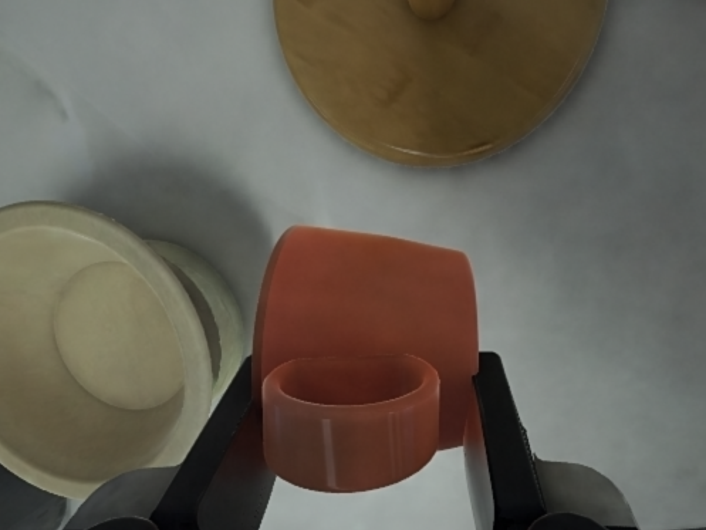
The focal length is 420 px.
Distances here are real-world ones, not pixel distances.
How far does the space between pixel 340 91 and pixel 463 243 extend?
103 mm

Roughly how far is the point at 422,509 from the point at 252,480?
231 millimetres

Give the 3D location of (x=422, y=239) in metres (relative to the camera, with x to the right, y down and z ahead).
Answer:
(0.042, -0.015, 0.234)

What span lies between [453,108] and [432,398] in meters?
0.180

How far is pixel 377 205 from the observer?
0.782ft

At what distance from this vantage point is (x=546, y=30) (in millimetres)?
188

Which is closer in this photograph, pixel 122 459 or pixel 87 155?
pixel 122 459

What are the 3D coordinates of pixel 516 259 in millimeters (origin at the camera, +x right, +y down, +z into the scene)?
(93, -3, 221)

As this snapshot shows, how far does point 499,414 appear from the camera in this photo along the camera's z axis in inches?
2.59

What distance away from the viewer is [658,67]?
0.188 metres

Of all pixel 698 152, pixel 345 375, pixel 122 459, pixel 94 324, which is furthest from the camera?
pixel 94 324

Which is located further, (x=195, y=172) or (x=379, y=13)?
(x=195, y=172)

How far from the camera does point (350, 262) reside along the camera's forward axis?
0.083 metres

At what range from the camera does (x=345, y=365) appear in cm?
7.4

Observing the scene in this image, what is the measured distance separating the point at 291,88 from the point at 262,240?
88 millimetres

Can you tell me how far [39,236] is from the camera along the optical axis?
23.5 cm

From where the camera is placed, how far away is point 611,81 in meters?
0.195
